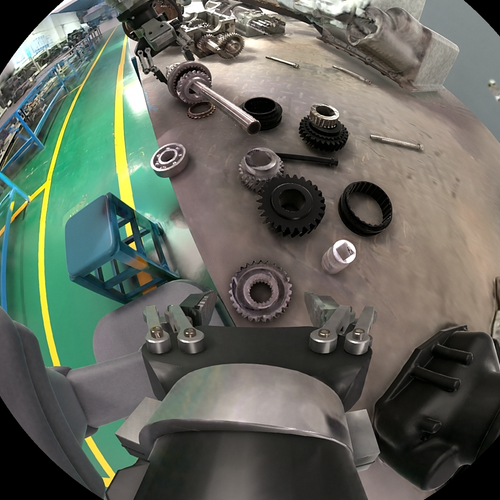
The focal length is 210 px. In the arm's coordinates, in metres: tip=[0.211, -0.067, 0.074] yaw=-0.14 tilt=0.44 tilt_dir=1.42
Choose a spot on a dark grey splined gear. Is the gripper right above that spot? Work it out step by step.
Dark grey splined gear: at (281, 291)
Where the gripper would land: (260, 295)
Gap right in the picture: about 0.020 m
Gap up in the picture: about 0.002 m
Picture right, in the arm's axes = (cos(yaw), sin(yaw)) = (cos(-0.14), sin(-0.14)) = (0.990, -0.140)
Picture up, in the arm's axes = (-sin(yaw), cos(yaw)) = (0.140, 0.990)
Move = gap right * picture right + gap up * picture up = 0.020 * (0.990, -0.140) + 0.002 * (0.140, 0.990) = (0.020, -0.001) m
Target = tip + move = (0.211, -0.067) + (0.020, -0.001) = (0.231, -0.068) m
Length of the move = sqrt(0.020^2 + (-0.001)^2) = 0.02002 m
Lined up (within 0.02 m)? 0.02002 >= 0.02, so no
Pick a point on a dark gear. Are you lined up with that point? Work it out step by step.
Dark gear: at (331, 142)
Where the gripper would land: (260, 295)
Gap right in the picture: about 0.092 m
Gap up in the picture: about 0.185 m
Picture right, in the arm's axes = (cos(yaw), sin(yaw)) = (cos(-0.14), sin(-0.14)) = (0.990, -0.140)
Picture up, in the arm's axes = (-sin(yaw), cos(yaw)) = (0.140, 0.990)
Move = gap right * picture right + gap up * picture up = 0.092 * (0.990, -0.140) + 0.185 * (0.140, 0.990) = (0.117, 0.170) m
Target = tip + move = (0.211, -0.067) + (0.117, 0.170) = (0.328, 0.103) m
Length of the move = sqrt(0.117^2 + 0.170^2) = 0.206 m
Lined up (within 0.02 m)? 0.206 >= 0.02, so no
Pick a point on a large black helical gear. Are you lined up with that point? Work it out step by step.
Large black helical gear: at (302, 194)
Where the gripper would land: (260, 295)
Gap right in the picture: about 0.042 m
Gap up in the picture: about 0.096 m
Picture right, in the arm's axes = (cos(yaw), sin(yaw)) = (cos(-0.14), sin(-0.14)) = (0.990, -0.140)
Picture up, in the arm's axes = (-sin(yaw), cos(yaw)) = (0.140, 0.990)
Move = gap right * picture right + gap up * picture up = 0.042 * (0.990, -0.140) + 0.096 * (0.140, 0.990) = (0.055, 0.089) m
Target = tip + move = (0.211, -0.067) + (0.055, 0.089) = (0.266, 0.022) m
Length of the move = sqrt(0.055^2 + 0.089^2) = 0.105 m
Lined up (within 0.02 m)? 0.105 >= 0.02, so no
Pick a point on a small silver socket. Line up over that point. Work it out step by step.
Small silver socket: at (341, 249)
Where the gripper would land: (260, 295)
Gap right in the picture: about 0.078 m
Gap up in the picture: about 0.040 m
Picture right, in the arm's axes = (cos(yaw), sin(yaw)) = (cos(-0.14), sin(-0.14)) = (0.990, -0.140)
Picture up, in the arm's axes = (-sin(yaw), cos(yaw)) = (0.140, 0.990)
Move = gap right * picture right + gap up * picture up = 0.078 * (0.990, -0.140) + 0.040 * (0.140, 0.990) = (0.083, 0.029) m
Target = tip + move = (0.211, -0.067) + (0.083, 0.029) = (0.294, -0.038) m
Length of the move = sqrt(0.083^2 + 0.029^2) = 0.088 m
Lined up before moving (within 0.02 m)? 0.088 >= 0.02, so no
